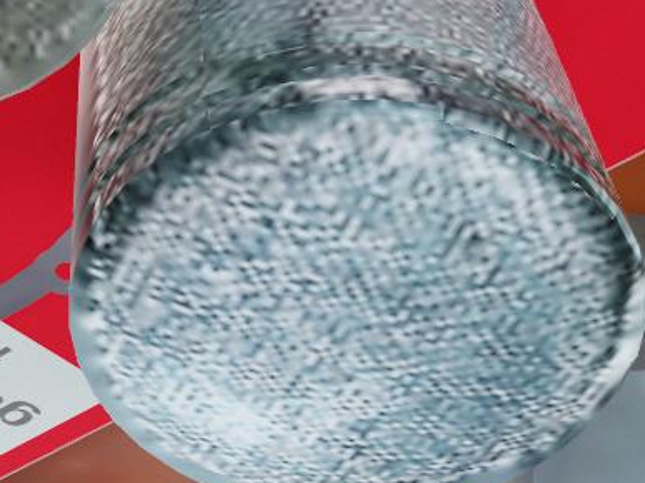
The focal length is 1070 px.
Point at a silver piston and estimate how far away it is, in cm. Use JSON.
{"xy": [340, 180], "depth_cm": 10.2}
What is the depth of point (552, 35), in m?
0.16
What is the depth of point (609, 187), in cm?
10.7
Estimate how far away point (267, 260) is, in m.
0.11
